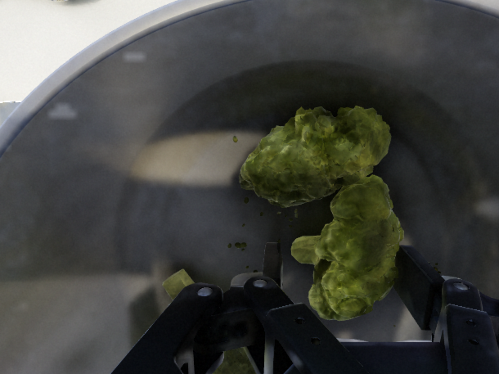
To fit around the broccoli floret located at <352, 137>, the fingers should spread 1.5 inches.
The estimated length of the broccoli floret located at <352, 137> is 2.6 inches.
